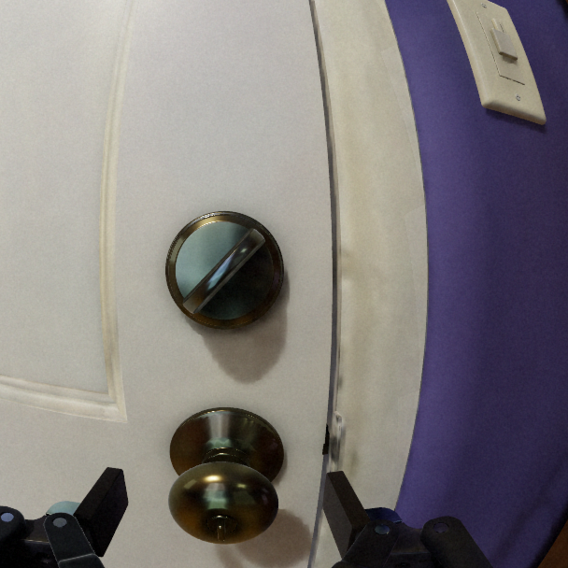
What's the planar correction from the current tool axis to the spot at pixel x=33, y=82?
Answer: Left: 5.9 in; up: 9.2 in.
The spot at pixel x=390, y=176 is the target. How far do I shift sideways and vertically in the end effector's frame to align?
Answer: Right: 3.5 in; up: 5.8 in.
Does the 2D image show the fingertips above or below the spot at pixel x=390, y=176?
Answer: Below.
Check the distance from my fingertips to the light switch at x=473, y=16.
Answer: Around 14.2 in.
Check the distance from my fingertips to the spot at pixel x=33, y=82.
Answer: Around 11.1 in.
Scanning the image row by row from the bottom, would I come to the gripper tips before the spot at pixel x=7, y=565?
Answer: No.
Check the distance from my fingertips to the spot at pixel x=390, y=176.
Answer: Around 6.9 in.
